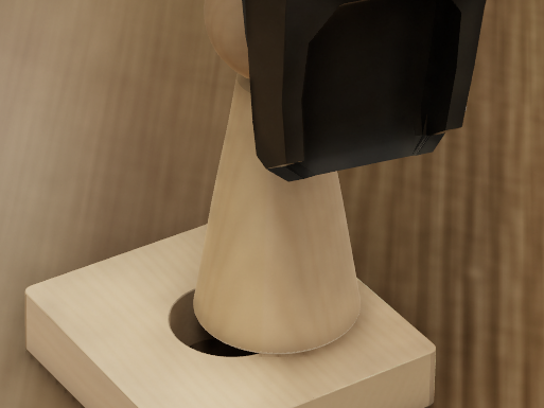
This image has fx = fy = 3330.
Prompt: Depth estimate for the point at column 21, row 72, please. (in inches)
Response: 21.9 inches

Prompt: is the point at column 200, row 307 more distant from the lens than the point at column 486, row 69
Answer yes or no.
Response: no

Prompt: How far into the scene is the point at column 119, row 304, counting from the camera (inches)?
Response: 19.1 inches

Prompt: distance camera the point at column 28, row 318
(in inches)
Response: 19.2 inches

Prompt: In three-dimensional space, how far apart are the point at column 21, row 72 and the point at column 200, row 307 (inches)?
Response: 3.6 inches

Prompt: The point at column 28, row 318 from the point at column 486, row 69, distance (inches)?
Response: 4.2 inches

